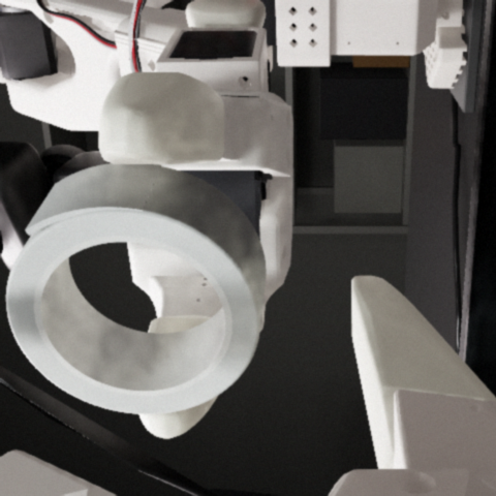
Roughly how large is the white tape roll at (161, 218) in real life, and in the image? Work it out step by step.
Real size: about 4.5 cm
Opposite edges: (21, 249), (260, 328)
Size in pixels = sqrt((260 - 21)^2 + (328 - 249)^2) = 252 px
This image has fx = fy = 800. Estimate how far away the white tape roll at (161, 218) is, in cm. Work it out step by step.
Distance from the camera = focal length * real size / size in pixels = 800 * 4.5 / 252 = 14.3 cm
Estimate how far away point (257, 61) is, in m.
0.234
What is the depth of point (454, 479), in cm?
7.9
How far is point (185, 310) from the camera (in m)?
0.209
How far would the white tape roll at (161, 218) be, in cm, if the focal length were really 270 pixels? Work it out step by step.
Distance from the camera = focal length * real size / size in pixels = 270 * 4.5 / 252 = 4.8 cm
